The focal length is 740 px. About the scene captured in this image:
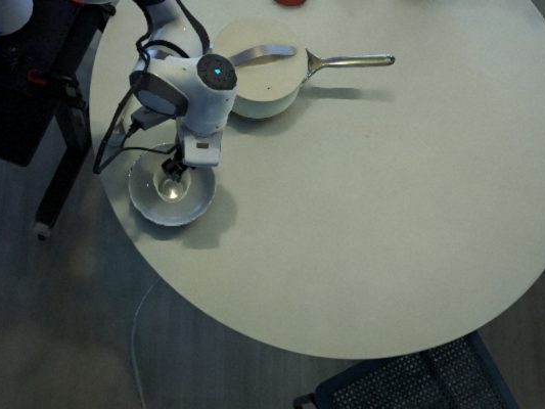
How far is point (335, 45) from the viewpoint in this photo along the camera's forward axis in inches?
67.37

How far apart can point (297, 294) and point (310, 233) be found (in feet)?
0.445

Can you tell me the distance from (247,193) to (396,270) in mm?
355

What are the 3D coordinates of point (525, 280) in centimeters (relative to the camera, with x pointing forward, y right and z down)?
(159.5, 54.6, 16.5)

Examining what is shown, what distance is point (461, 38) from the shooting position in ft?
5.770

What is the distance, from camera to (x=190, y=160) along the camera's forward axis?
4.251 feet

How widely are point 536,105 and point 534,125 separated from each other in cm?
5.1

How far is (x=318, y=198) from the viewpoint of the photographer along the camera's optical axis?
159.3 cm

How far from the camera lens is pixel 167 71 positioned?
3.966 feet

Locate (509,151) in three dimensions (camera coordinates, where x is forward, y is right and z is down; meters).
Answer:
(1.684, 0.542, -0.120)

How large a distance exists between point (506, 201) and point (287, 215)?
496 mm

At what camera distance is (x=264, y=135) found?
1.622 meters

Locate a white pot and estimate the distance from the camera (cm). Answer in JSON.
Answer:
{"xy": [342, 62], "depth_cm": 156.2}

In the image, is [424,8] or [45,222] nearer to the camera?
[424,8]

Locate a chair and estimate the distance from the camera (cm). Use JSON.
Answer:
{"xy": [368, 365], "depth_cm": 181.7}

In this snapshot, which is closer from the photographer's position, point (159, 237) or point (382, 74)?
point (159, 237)

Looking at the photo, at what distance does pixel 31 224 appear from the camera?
2160 millimetres

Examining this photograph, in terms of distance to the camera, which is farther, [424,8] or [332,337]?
[424,8]

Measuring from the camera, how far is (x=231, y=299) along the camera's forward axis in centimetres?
150.6

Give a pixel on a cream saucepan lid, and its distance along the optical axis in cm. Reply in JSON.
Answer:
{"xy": [260, 70], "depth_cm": 152.7}
